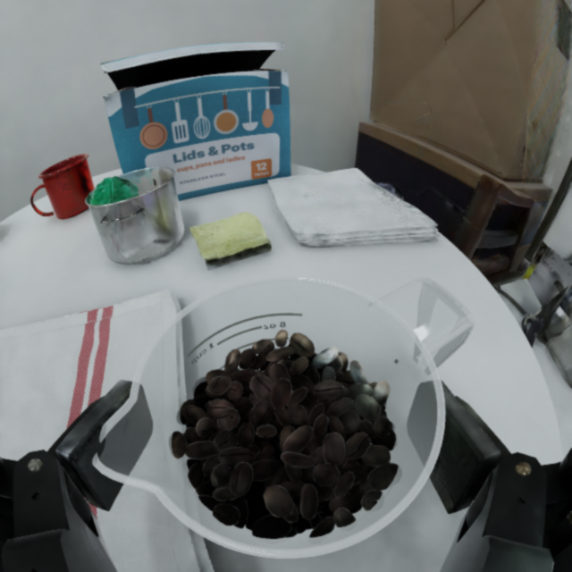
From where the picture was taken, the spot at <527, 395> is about 14cm away.
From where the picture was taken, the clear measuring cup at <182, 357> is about 9cm away.
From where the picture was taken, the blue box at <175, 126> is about 28cm away.
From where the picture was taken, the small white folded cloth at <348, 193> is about 33cm away.
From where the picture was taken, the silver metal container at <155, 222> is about 23cm away.
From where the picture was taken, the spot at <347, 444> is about 7cm away.
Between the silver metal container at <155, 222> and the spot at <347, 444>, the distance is 23cm.
